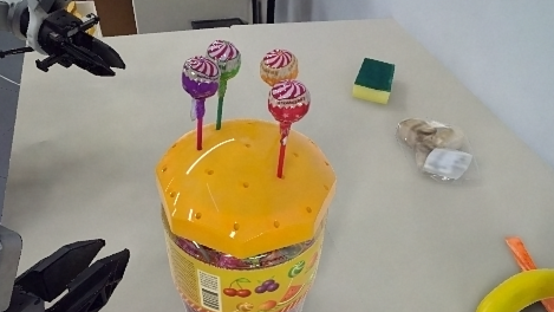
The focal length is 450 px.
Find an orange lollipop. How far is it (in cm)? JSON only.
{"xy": [284, 62], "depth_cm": 31.7}
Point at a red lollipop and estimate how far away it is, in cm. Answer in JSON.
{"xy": [285, 95], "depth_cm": 28.5}
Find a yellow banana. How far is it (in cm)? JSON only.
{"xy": [523, 292], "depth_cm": 51.8}
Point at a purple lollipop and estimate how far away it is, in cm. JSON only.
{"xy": [204, 82], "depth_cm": 29.9}
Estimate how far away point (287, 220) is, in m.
0.336
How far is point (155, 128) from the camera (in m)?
0.733
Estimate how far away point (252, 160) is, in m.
0.347
